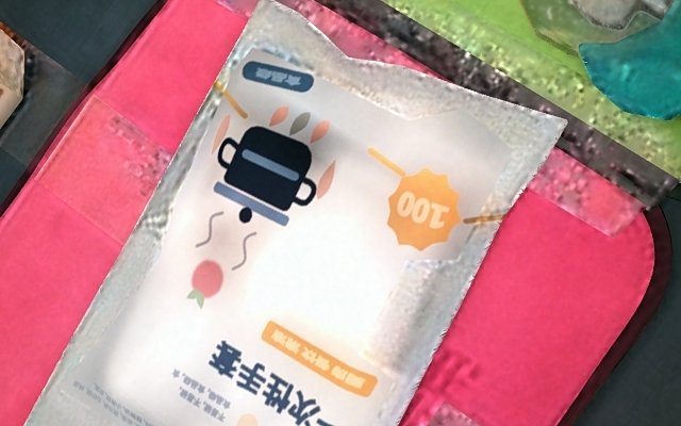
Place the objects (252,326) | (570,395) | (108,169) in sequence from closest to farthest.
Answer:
(570,395), (252,326), (108,169)

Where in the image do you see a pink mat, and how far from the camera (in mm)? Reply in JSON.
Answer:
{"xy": [494, 364], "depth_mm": 615}

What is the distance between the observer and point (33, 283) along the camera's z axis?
702mm

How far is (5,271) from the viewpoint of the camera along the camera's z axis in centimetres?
70.9

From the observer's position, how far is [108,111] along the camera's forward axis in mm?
713

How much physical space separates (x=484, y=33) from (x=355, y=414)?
185 millimetres

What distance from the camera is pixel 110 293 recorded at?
683 millimetres

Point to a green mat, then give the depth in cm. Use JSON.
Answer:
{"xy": [511, 28], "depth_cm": 65.2}

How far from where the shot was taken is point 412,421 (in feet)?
2.038

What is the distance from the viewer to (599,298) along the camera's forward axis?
0.607 metres

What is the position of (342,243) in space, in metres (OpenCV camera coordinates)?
(0.001, 0.014, 0.637)

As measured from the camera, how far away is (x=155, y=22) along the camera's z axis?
2.352ft

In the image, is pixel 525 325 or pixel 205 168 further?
pixel 205 168

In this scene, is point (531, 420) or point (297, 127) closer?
point (531, 420)

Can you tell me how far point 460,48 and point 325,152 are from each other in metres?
0.080

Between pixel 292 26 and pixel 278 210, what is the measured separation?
96 millimetres

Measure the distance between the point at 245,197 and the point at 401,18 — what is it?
0.113 m

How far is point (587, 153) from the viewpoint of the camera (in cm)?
62.4

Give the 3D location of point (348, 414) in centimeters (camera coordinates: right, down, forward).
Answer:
(0.3, 8.8, 62.0)
